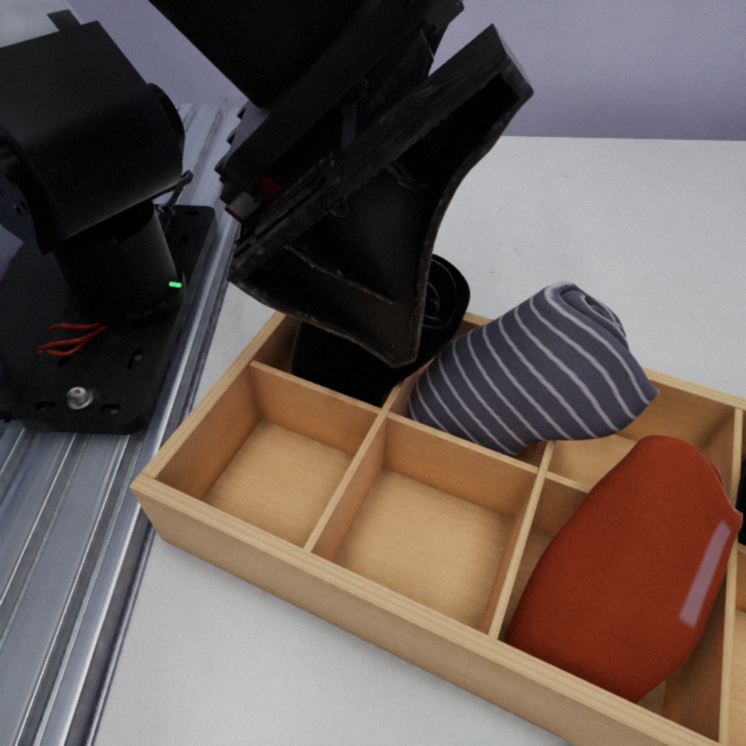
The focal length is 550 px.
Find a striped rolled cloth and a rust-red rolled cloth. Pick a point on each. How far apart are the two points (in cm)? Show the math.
Striped rolled cloth: at (565, 352), depth ≈ 22.3 cm
Rust-red rolled cloth: at (632, 552), depth ≈ 19.7 cm
Gap in the image plane ≈ 7.5 cm
Depth gap = 22.3 − 19.7 = 2.6 cm
Distance = √(gap in the image plane² + depth gap²) = √(7.5² + 2.6²) = 7.9 cm
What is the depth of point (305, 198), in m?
0.152
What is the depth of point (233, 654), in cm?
23.2
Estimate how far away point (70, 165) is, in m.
0.232
